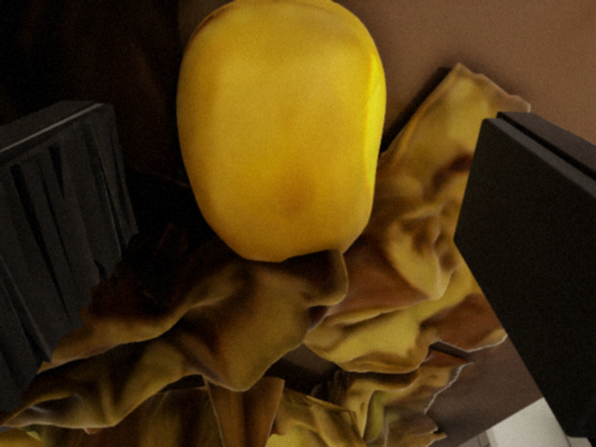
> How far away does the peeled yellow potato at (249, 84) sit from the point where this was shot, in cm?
Close to 8.5cm.
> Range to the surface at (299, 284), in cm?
Looks like 10.8cm.
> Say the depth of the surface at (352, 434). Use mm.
193mm from the camera.
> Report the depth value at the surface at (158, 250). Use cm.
Estimated at 13.6cm.
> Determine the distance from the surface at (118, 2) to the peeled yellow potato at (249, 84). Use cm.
4.0cm or so.
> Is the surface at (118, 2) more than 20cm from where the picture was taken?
No
